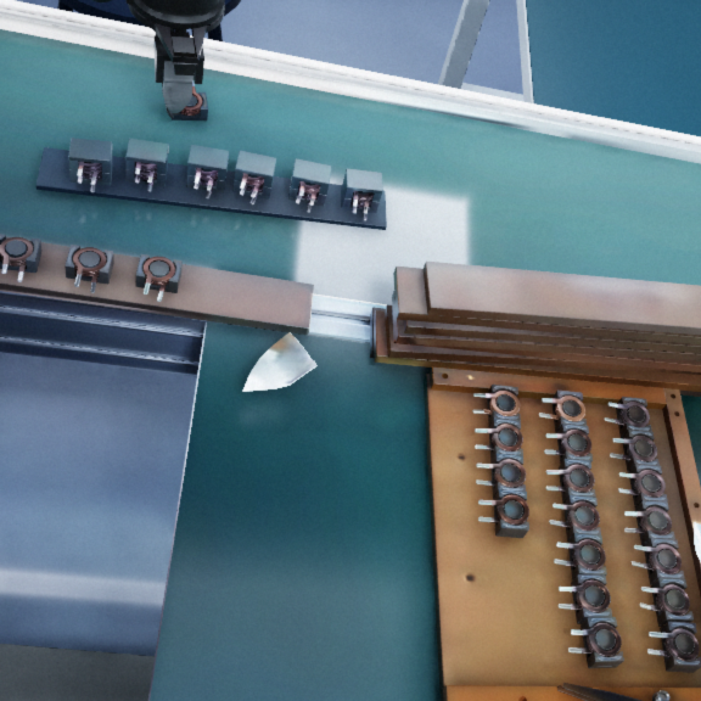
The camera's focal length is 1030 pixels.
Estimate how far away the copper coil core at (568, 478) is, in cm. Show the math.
True size ~ 3.1 cm
Endpoints: (565, 458), (572, 495)
Apparent size = sqrt((572 - 565)**2 + (495 - 458)**2) = 38 px
Distance from the camera = focal length * true size / apparent size = 1030 * 3.1 / 38 = 84.0 cm
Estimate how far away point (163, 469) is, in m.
1.57
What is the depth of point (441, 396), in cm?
85.1
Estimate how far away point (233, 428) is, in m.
0.80
